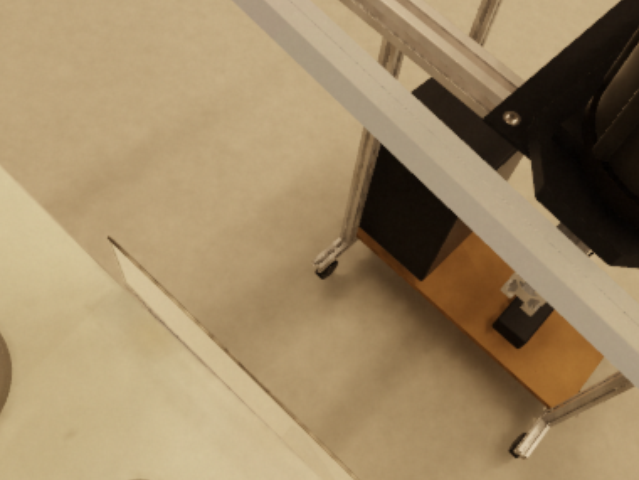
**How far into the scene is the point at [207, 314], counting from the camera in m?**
0.999 m

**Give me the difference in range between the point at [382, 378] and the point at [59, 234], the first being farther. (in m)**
0.671 m

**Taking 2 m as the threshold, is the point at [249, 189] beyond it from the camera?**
no

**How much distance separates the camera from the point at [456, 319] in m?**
0.930 m

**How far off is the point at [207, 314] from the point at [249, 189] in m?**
0.253 m

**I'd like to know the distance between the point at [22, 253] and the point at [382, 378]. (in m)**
0.751 m

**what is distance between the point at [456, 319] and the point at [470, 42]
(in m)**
0.680 m

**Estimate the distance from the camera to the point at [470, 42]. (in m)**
0.307 m

